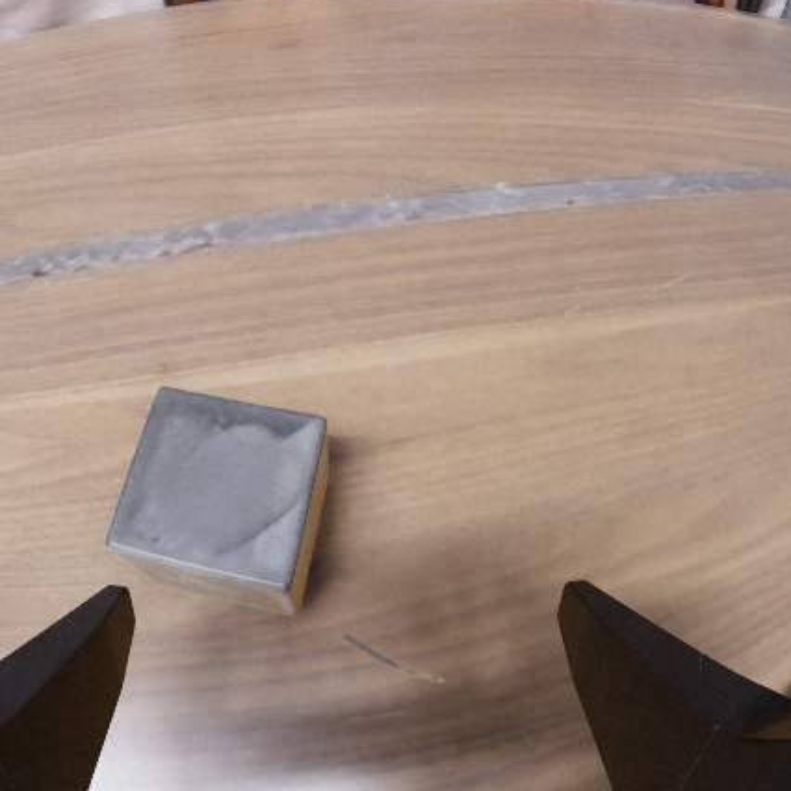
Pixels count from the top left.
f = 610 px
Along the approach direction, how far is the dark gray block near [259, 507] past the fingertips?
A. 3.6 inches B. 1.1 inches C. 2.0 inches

C

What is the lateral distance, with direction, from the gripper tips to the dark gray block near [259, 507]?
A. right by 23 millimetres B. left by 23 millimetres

B

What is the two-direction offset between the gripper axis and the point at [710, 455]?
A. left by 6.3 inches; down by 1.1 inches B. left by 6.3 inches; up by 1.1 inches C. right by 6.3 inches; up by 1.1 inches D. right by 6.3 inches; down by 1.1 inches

D

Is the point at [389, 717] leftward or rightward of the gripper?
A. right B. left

A

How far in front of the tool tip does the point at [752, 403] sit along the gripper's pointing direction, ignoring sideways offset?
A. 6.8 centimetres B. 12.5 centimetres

B

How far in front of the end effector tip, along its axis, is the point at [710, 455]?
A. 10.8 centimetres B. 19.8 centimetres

A

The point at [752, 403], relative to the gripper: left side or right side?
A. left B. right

B

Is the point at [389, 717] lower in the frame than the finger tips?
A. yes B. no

A

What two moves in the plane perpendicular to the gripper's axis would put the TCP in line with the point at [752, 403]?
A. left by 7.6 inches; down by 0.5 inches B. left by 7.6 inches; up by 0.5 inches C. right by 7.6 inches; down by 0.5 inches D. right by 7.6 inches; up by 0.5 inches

C

